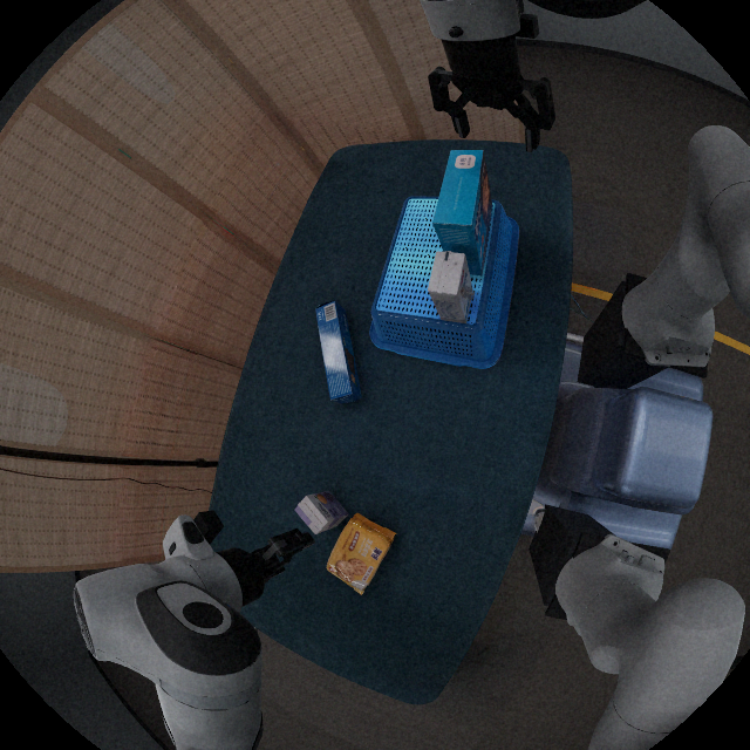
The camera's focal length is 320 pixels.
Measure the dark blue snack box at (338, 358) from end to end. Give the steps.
True size ≈ 21.4 cm
Opposite edges: (328, 302), (347, 402)
Size in pixels = √((347 − 328)² + (402 − 302)²) = 102 px
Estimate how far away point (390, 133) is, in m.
1.080
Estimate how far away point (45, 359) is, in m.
0.625
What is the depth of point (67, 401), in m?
0.719
